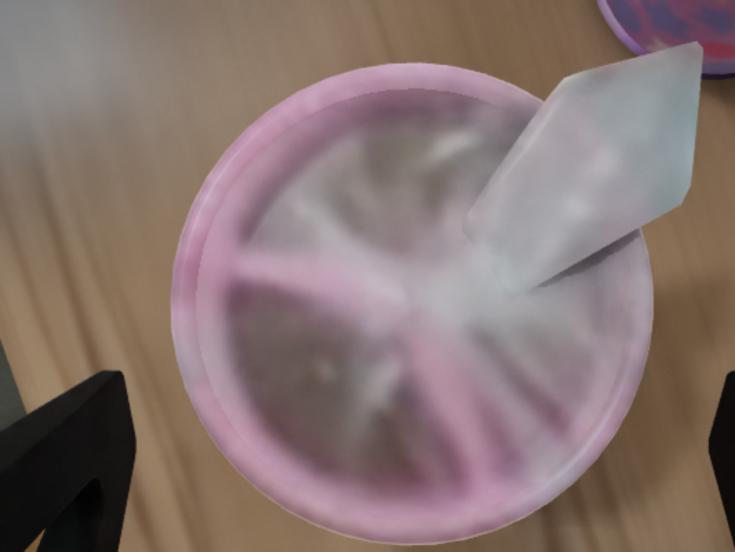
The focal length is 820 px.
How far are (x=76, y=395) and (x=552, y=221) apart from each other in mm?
61

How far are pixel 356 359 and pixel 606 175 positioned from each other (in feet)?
0.124

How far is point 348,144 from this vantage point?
105mm

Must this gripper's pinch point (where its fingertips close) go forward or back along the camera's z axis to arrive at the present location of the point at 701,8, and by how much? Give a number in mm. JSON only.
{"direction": "forward", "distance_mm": 53}

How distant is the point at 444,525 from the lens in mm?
105

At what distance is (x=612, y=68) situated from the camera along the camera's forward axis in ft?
0.322

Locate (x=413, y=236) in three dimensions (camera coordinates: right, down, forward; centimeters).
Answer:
(0.6, -0.5, 10.3)

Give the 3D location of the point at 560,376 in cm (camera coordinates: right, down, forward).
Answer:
(2.5, 1.3, 10.6)

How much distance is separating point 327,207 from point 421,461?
0.114ft

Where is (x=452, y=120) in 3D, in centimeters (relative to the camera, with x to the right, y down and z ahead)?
(1.1, -2.0, 10.5)

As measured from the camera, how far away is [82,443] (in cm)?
9.5

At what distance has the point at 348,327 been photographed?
10.3cm

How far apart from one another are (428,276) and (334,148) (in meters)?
0.020

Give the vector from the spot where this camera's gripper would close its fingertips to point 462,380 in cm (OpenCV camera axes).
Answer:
(0.4, -0.5, -1.0)

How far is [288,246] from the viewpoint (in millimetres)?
104

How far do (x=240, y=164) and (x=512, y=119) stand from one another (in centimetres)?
3.5

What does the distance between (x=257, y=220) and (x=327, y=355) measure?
1.9 cm

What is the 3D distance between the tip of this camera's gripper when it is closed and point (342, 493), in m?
0.017

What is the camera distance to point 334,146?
0.345ft

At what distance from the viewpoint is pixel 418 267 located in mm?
102

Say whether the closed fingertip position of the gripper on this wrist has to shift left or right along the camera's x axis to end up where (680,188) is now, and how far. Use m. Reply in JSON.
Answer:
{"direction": "right", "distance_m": 0.030}

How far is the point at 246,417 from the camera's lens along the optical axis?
0.106 meters
